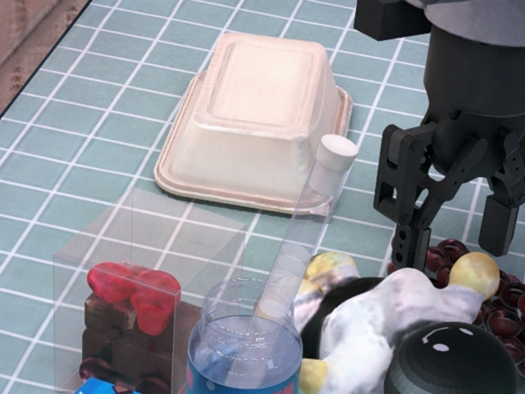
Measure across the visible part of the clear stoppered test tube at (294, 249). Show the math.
Actual size ≈ 1.9 cm
Opposite edges: (280, 244), (312, 257)
Apparent size = sqrt((312 - 280)^2 + (257 - 244)^2) = 35 px
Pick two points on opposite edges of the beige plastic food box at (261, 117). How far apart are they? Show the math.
Actual size ≈ 12.3 cm
Opposite edges: (183, 105), (341, 131)
Apparent size = sqrt((341 - 183)^2 + (131 - 105)^2) = 160 px
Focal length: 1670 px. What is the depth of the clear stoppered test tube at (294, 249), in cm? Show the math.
Distance from the camera = focal length * actual size / apparent size = 1670 * 1.9 / 35 = 90.7 cm
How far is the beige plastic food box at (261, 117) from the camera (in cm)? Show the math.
Distance from the camera = focal length * actual size / apparent size = 1670 * 12.3 / 160 = 128.4 cm
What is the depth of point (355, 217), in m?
1.181
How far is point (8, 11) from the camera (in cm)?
183.1
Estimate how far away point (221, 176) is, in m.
1.181
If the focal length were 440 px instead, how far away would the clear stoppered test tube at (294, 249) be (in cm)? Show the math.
Distance from the camera = focal length * actual size / apparent size = 440 * 1.9 / 35 = 23.9 cm
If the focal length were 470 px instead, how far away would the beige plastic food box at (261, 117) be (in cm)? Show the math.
Distance from the camera = focal length * actual size / apparent size = 470 * 12.3 / 160 = 36.1 cm
